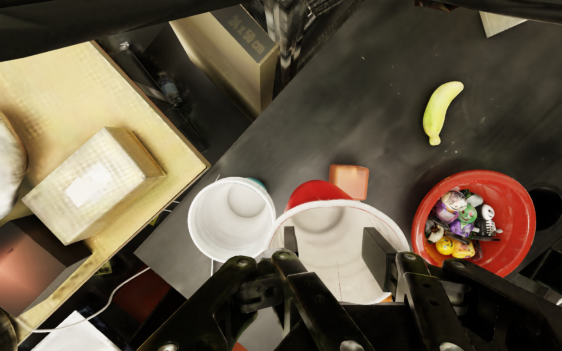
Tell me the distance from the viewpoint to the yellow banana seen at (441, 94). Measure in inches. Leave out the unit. 14.2
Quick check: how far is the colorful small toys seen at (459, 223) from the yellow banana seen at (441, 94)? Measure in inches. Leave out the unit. 7.6
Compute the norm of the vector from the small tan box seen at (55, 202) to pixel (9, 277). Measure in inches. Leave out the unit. 5.0
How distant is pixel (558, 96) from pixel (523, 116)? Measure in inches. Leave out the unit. 2.2
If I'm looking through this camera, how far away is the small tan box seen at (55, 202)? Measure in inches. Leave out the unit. 13.6
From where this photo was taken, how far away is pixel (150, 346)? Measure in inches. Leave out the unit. 2.7
